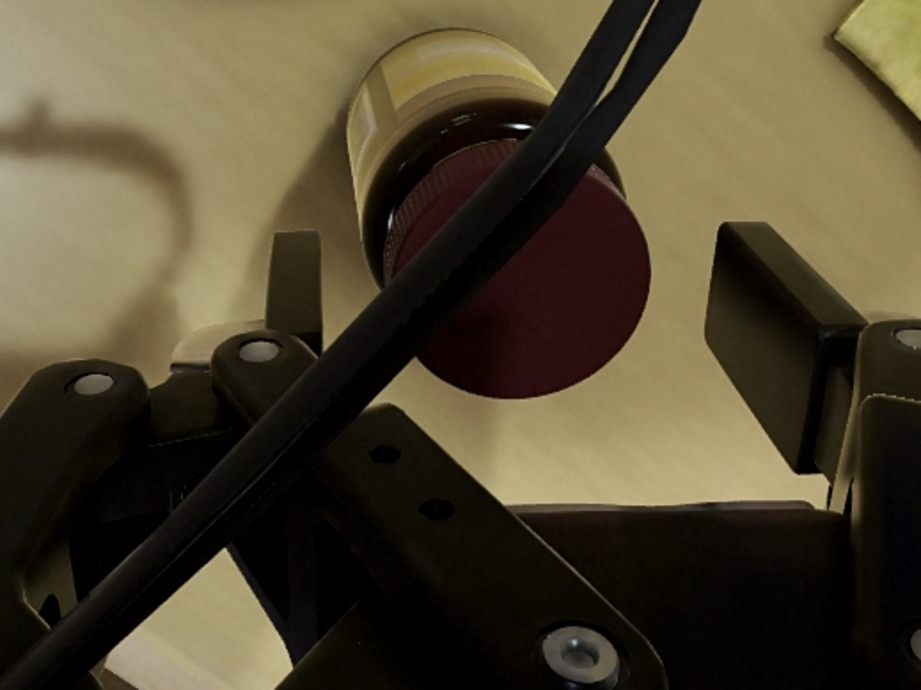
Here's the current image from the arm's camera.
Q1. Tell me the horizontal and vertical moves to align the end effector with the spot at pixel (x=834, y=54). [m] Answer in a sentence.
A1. In the wrist camera view, aligning the jaws with the spot at pixel (x=834, y=54) takes a move of 0.087 metres to the right and 0.017 metres up.

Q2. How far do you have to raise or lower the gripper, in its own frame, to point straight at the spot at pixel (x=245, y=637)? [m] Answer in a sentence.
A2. For the arm to point straight at the spot at pixel (x=245, y=637), its up/down shift in gripper coordinates is 0.153 metres down.

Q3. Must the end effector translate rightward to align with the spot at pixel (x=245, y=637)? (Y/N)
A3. N.

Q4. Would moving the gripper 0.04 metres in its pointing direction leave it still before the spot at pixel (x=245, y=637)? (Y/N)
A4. Y.

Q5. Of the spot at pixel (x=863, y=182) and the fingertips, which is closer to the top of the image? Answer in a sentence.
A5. The spot at pixel (x=863, y=182) is nearer the top of the image than the fingertips.

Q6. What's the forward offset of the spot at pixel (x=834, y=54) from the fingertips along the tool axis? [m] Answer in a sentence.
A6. Measured along the approach axis, the fingertips are short of the spot at pixel (x=834, y=54) by 0.081 metres.

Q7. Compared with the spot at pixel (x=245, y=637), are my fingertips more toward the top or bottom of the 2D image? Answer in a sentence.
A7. The fingertips are closer to the top edge than the spot at pixel (x=245, y=637).

